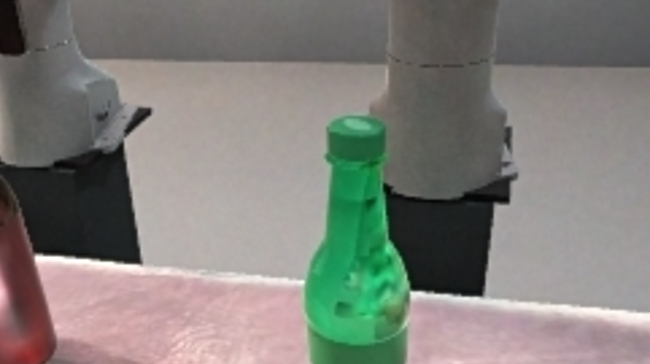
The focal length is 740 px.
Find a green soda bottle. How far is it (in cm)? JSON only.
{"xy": [346, 332], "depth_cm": 41.4}
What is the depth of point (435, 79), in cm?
74.9
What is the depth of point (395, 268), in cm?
41.2
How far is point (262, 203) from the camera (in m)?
2.403
